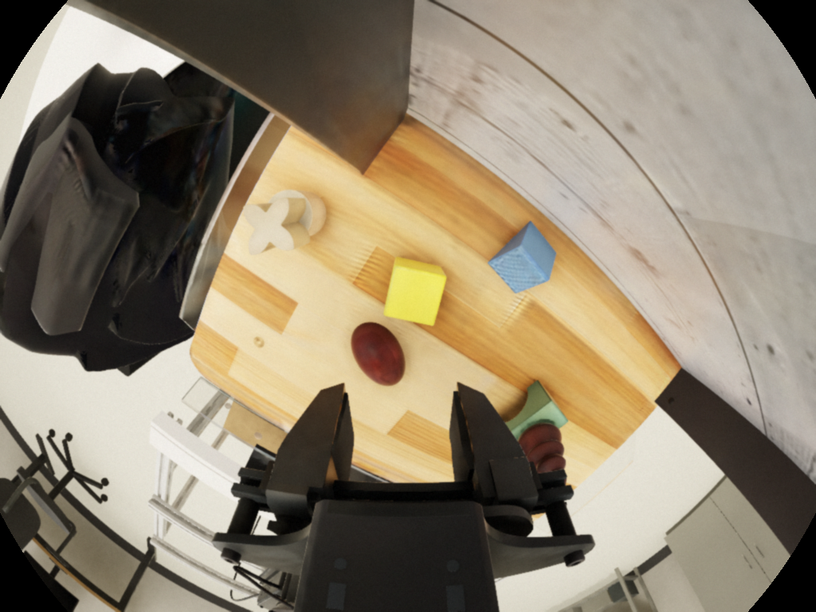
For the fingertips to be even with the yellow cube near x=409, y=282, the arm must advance 0.069 m.
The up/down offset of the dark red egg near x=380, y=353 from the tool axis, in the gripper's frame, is 0.024 m down.
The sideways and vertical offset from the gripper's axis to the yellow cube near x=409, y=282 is 0.002 m right and 0.027 m up.
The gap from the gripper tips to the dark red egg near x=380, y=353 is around 0.083 m.
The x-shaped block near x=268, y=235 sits 0.133 m from the camera.
